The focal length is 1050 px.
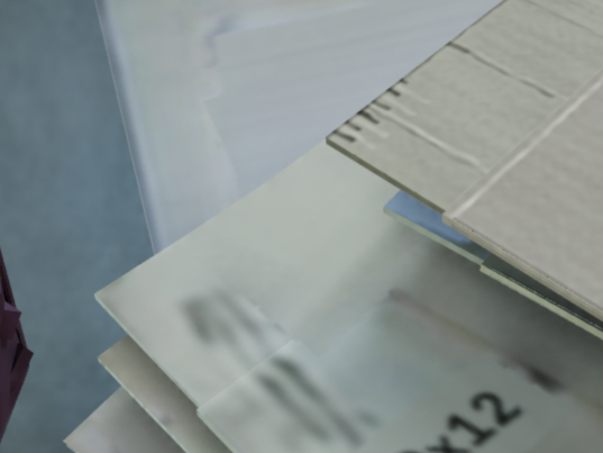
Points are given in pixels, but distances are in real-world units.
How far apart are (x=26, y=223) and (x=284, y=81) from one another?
0.48m

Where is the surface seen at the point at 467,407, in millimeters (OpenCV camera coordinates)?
(48, 53, 305)

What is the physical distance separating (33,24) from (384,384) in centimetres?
57.7

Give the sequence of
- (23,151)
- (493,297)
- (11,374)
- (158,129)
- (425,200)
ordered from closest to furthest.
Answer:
(11,374) < (425,200) < (493,297) < (158,129) < (23,151)

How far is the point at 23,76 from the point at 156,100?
38.3 cm

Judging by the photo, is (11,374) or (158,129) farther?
(158,129)

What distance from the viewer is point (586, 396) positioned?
0.992 feet

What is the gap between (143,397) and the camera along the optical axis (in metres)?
0.34

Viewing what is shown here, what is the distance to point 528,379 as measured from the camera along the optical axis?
308 millimetres

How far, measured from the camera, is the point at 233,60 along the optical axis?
1.628 ft

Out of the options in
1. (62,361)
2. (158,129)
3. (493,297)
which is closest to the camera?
(493,297)

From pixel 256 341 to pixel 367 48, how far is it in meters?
0.21

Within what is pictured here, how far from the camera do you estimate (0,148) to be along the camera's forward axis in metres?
0.86

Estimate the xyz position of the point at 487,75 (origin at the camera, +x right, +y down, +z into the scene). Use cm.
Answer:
(5.7, -4.6, 31.7)

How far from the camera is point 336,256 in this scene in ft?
1.13

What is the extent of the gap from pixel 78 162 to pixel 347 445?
628 millimetres

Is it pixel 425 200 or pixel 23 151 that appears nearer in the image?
pixel 425 200

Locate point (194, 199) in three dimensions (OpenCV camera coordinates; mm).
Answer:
(-44, -11, 438)

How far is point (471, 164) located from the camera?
292 millimetres

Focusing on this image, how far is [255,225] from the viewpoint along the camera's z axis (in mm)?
358

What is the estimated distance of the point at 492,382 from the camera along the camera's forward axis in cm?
30.9

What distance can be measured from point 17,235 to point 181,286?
0.60 m
